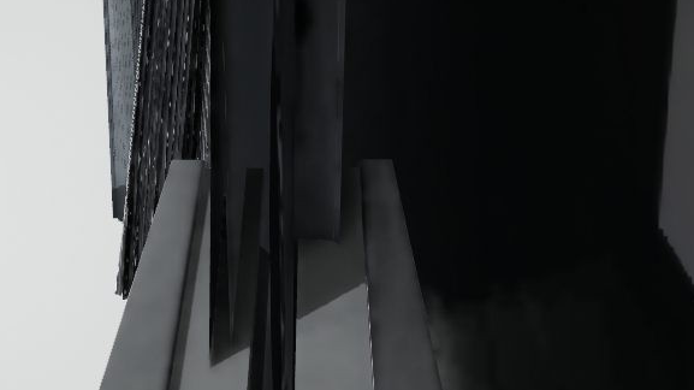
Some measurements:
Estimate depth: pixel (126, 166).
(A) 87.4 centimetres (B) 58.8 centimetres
A
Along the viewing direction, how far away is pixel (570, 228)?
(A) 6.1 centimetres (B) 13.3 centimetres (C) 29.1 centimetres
B
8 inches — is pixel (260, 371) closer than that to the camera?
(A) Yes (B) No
A
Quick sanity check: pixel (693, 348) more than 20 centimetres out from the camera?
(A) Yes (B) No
B
